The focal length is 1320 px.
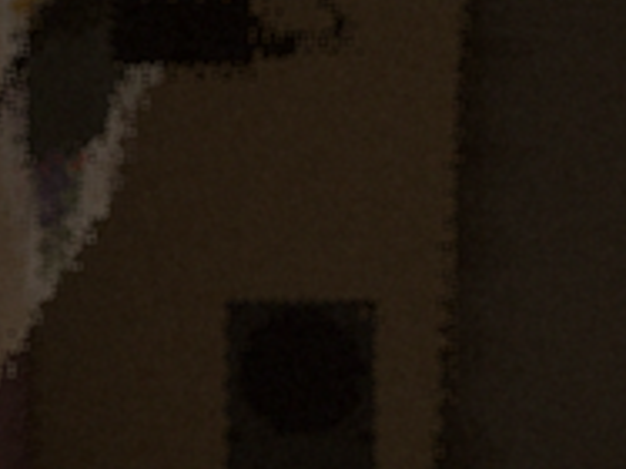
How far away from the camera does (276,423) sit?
0.103 meters

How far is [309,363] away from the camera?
0.104m

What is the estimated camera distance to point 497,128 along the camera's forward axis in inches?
4.16

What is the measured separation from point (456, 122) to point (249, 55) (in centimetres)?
1.7

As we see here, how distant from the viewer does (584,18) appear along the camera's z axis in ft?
0.350

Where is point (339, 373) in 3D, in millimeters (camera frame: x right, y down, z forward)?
(2, 11, 103)

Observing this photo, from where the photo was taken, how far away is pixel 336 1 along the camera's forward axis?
0.107 m

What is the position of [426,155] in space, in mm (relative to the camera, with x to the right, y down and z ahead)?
(9, -6, 105)

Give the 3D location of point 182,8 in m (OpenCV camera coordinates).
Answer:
(-0.010, -0.018, 0.107)

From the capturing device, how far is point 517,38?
0.107 m

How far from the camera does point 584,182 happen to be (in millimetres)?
105

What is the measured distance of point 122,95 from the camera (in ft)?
0.347

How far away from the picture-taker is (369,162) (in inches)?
4.15
